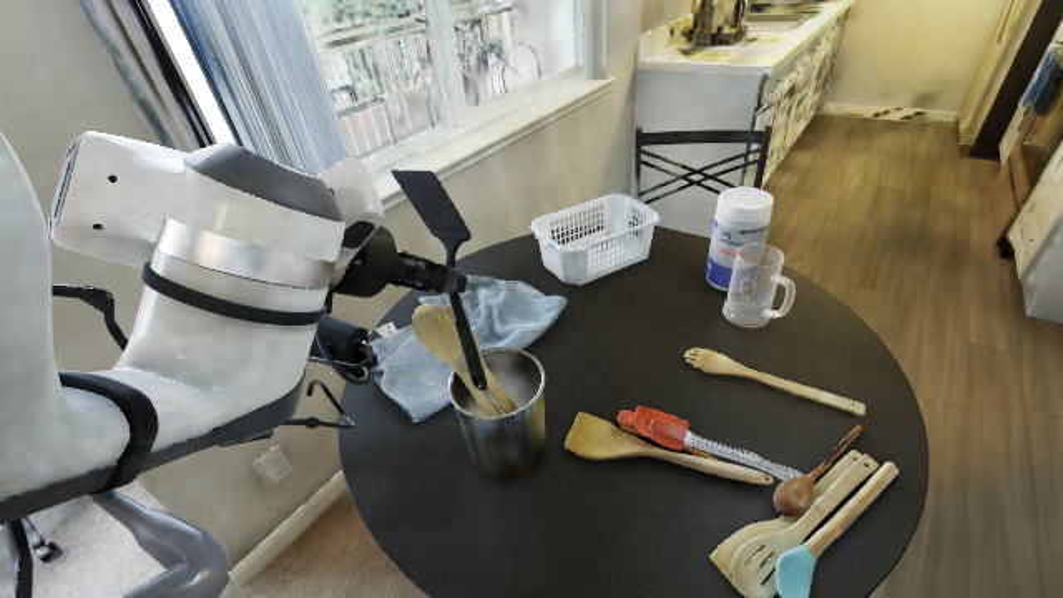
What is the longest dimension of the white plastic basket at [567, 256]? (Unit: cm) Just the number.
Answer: 30.3
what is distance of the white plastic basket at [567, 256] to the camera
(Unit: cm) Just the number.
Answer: 109.1
